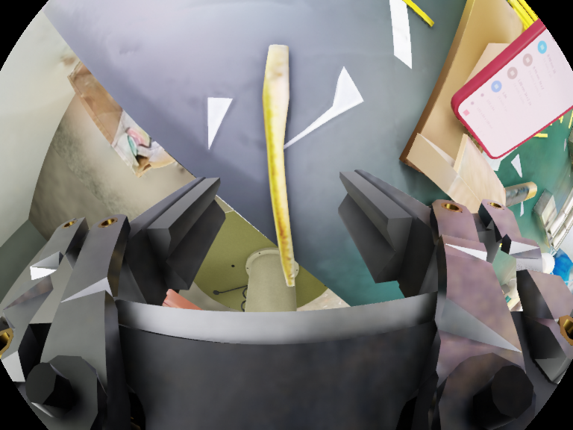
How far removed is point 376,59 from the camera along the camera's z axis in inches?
4.61

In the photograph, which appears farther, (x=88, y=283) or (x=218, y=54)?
(x=218, y=54)

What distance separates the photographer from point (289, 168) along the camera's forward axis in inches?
6.39

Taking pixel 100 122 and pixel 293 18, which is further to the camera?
pixel 100 122

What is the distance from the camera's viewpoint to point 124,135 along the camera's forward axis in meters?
0.511

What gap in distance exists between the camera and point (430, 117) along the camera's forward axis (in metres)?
0.129

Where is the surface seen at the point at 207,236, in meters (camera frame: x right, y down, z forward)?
(-0.031, 0.008, 0.084)

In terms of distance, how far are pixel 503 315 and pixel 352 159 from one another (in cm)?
15.6

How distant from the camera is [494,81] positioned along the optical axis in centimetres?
7.4

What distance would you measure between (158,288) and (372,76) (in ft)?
0.550

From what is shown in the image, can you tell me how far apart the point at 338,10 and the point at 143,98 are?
5.96 inches

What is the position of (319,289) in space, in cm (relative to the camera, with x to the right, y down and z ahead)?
(13.6, 30.4, 86.2)

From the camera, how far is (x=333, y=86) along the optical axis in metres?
0.129

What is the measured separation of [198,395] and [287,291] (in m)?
0.638

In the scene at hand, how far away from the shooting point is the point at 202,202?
78 mm

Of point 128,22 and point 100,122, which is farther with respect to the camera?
point 100,122

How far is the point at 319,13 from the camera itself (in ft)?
0.330
